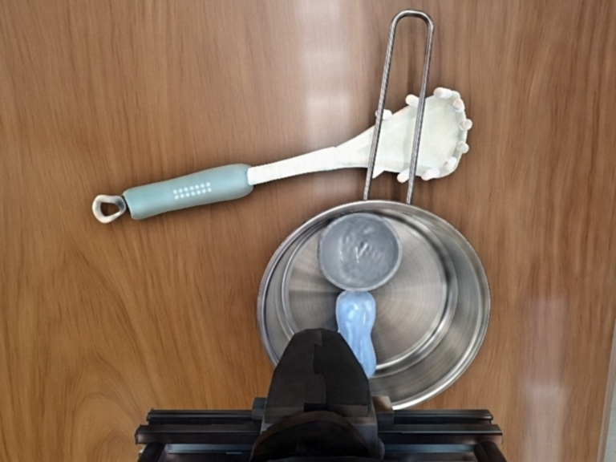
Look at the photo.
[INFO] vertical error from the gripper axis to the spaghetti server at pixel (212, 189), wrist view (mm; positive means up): 61
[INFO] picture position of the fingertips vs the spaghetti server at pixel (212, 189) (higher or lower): lower
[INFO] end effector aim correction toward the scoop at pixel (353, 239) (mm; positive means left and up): [-17, 38]
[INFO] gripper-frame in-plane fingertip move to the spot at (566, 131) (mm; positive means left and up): [-111, 86]
